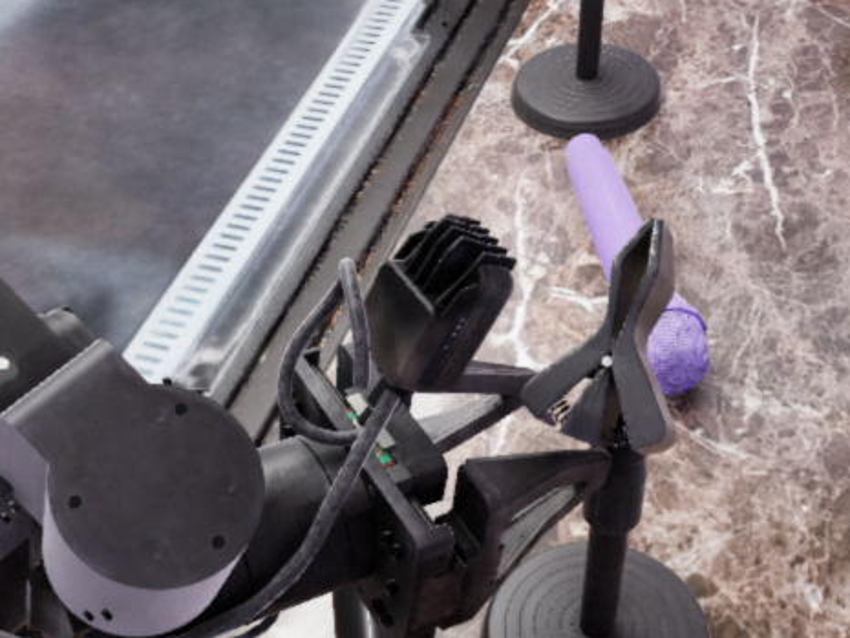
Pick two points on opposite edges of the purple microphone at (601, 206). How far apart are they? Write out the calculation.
Real span ≈ 3.2 cm
Edge pixels: (583, 213), (630, 196)
Apparent span = sqrt((630 - 583)^2 + (213 - 196)^2) = 50 px
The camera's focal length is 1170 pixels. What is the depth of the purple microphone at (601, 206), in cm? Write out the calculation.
Depth = focal length * real span / apparent span = 1170 * 3.2 / 50 = 74.9 cm
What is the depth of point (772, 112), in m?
0.854
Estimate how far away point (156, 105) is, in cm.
91.7
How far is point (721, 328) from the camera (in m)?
0.716
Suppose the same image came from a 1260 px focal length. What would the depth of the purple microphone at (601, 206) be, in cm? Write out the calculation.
Depth = focal length * real span / apparent span = 1260 * 3.2 / 50 = 80.6 cm
